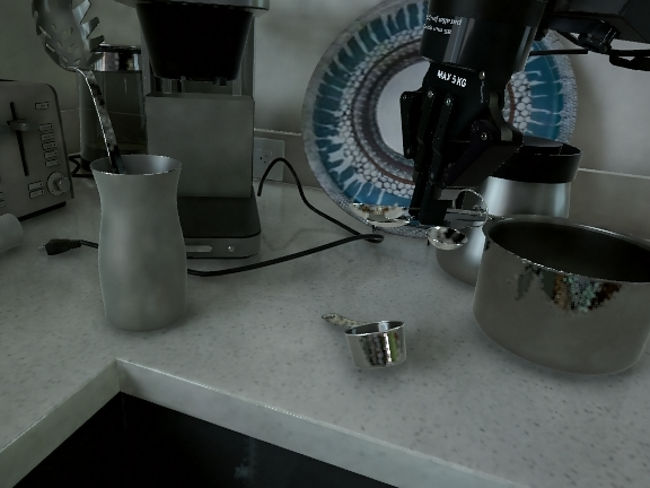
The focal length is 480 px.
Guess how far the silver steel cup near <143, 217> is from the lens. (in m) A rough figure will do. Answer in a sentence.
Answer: It's roughly 0.42 m from the lens.
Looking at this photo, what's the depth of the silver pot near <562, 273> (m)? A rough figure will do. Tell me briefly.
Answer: Maybe 0.42 m.
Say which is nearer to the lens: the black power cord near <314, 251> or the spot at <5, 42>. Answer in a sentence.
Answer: That would be the black power cord near <314, 251>.
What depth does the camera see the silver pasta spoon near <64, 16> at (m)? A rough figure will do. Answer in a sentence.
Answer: I'd estimate 0.46 m.
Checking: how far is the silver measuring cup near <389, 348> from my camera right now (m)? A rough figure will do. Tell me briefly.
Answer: Roughly 0.41 m from the viewpoint.
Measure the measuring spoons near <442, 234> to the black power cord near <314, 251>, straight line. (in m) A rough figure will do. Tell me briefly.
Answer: Somewhere around 0.23 m.
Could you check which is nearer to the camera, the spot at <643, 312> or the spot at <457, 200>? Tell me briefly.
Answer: Closer: the spot at <643, 312>
